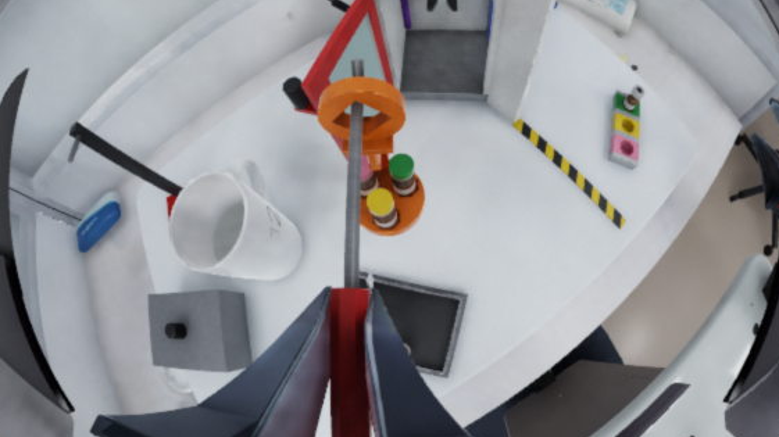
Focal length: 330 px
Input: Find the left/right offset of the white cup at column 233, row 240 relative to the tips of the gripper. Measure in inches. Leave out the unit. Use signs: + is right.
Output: -5.4
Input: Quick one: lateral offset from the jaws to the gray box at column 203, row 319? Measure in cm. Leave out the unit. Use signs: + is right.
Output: -17.4
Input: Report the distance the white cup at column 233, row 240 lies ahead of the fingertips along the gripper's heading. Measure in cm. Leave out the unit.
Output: 15.3
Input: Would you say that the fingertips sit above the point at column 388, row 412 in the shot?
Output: yes
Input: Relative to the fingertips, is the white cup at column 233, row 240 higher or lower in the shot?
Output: higher
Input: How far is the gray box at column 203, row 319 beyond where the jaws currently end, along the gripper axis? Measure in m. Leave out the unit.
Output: 0.105
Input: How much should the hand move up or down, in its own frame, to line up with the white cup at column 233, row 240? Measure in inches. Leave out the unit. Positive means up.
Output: -3.5
